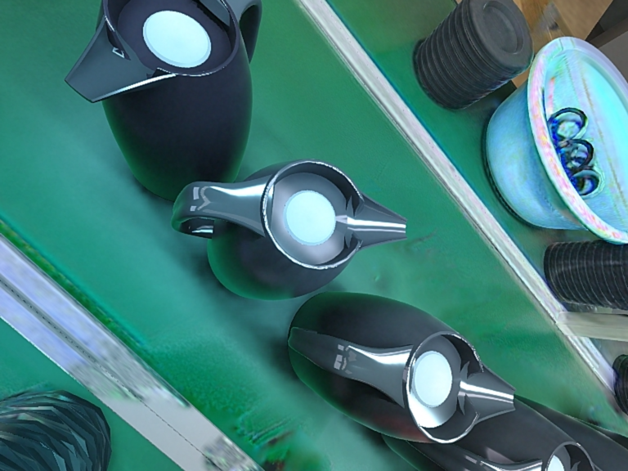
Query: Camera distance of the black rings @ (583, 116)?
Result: 56.6 cm
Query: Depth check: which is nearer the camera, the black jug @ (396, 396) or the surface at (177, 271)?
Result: the black jug @ (396, 396)
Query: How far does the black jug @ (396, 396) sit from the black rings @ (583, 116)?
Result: 70.1 cm
